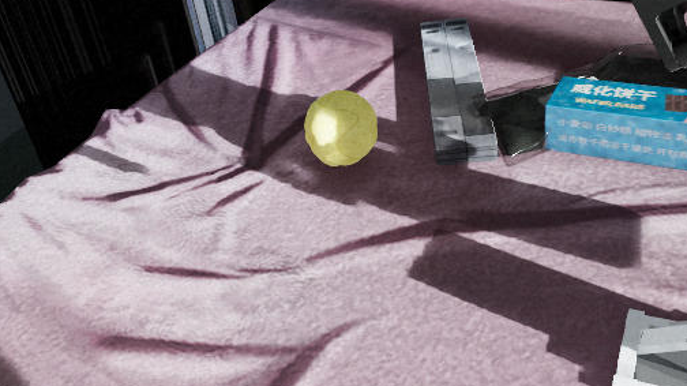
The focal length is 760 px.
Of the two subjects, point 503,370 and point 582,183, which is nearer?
point 503,370

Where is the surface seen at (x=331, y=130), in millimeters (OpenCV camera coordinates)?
(-10, -55, 671)

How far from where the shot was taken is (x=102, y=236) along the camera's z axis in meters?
0.67

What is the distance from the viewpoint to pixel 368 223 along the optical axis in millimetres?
640

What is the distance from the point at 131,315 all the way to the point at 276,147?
0.25 meters

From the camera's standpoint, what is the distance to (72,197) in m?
0.74

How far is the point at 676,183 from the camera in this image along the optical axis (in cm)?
62.7

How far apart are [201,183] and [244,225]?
91 millimetres

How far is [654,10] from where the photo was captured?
0.29 m

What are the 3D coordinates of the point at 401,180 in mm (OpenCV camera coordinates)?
(52, -11, 684)

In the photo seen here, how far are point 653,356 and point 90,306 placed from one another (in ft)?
1.33

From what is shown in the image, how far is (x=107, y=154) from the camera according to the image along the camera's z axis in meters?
0.81

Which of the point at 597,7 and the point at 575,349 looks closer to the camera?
the point at 575,349

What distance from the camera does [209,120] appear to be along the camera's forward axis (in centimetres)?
83.4

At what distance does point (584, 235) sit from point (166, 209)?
36.5cm

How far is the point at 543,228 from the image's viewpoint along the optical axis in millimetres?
603

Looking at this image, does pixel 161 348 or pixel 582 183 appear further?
pixel 582 183

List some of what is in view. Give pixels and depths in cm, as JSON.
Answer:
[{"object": "long grey bar", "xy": [475, 138], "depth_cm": 69.1}, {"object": "yellow ball", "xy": [326, 126], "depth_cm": 67.2}]
